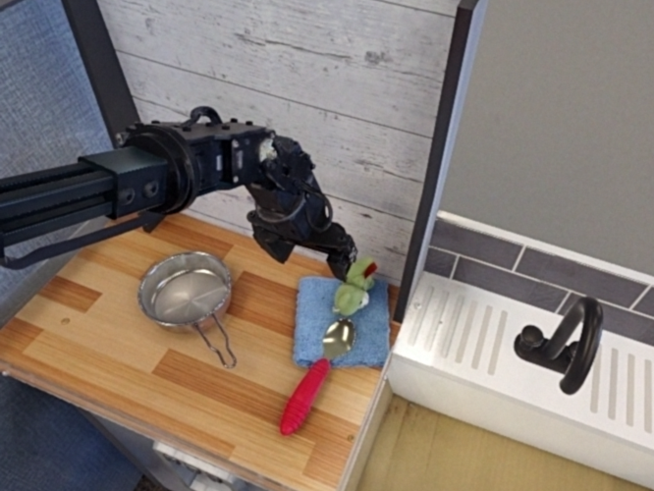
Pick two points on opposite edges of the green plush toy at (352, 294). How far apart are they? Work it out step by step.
Physical size ≈ 6.6 cm
Edge pixels: (345, 316), (365, 257)
Apparent size = √((365 - 345)² + (316 - 257)²) = 62 px
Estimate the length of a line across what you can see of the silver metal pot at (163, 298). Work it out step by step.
Physical size ≈ 8.7 cm
Edge pixels: (182, 333), (224, 263)
Apparent size = √((224 - 182)² + (333 - 263)²) = 82 px
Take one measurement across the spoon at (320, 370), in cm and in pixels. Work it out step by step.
Physical size ≈ 13.2 cm
Edge pixels: (284, 435), (350, 320)
Apparent size = √((350 - 284)² + (435 - 320)²) = 133 px
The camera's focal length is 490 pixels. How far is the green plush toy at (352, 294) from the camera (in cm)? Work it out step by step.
Depth = focal length × physical size / apparent size = 490 × 6.6 / 62 = 52.2 cm
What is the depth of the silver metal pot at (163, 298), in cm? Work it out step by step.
Depth = focal length × physical size / apparent size = 490 × 8.7 / 82 = 52.0 cm
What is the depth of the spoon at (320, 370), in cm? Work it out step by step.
Depth = focal length × physical size / apparent size = 490 × 13.2 / 133 = 48.6 cm
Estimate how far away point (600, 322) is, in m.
0.409
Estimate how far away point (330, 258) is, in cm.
42.1
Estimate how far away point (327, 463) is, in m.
0.457
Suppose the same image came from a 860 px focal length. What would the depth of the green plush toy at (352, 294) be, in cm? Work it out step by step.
Depth = focal length × physical size / apparent size = 860 × 6.6 / 62 = 91.5 cm
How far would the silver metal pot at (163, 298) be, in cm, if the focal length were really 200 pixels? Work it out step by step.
Depth = focal length × physical size / apparent size = 200 × 8.7 / 82 = 21.2 cm
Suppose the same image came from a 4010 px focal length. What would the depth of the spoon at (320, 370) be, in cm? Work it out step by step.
Depth = focal length × physical size / apparent size = 4010 × 13.2 / 133 = 398.0 cm
